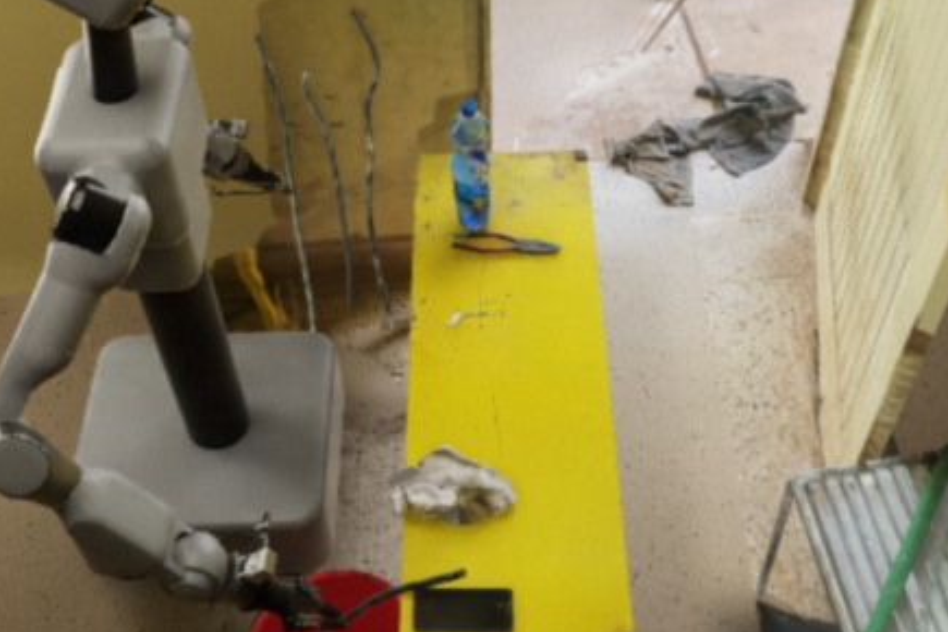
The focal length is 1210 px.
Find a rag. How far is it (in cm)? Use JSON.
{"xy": [445, 495], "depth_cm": 198.6}
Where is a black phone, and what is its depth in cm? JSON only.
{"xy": [471, 606], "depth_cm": 190.6}
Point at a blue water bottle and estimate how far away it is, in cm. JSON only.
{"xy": [476, 192], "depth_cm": 235.8}
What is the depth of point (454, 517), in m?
1.999
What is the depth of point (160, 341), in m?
2.188
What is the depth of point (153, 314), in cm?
212.5
